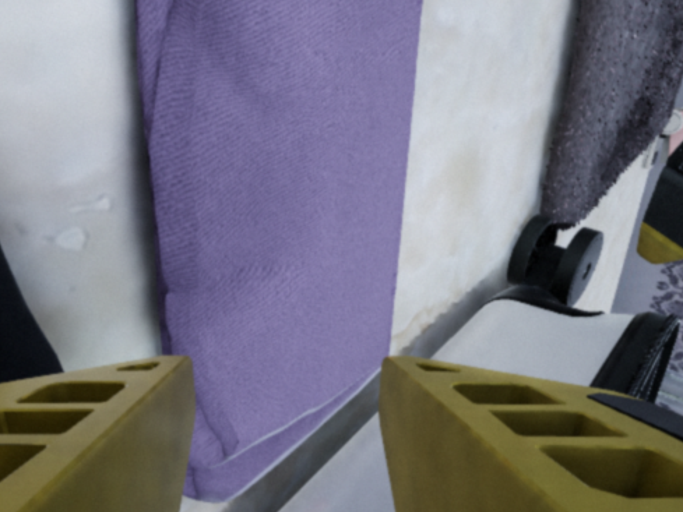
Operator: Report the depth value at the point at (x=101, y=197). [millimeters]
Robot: approximately 130 millimeters
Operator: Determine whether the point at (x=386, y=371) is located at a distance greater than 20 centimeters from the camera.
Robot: no
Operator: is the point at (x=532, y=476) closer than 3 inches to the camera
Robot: yes
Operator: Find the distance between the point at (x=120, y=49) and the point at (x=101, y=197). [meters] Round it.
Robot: approximately 0.04 meters
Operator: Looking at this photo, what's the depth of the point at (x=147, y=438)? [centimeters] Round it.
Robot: approximately 6 centimeters
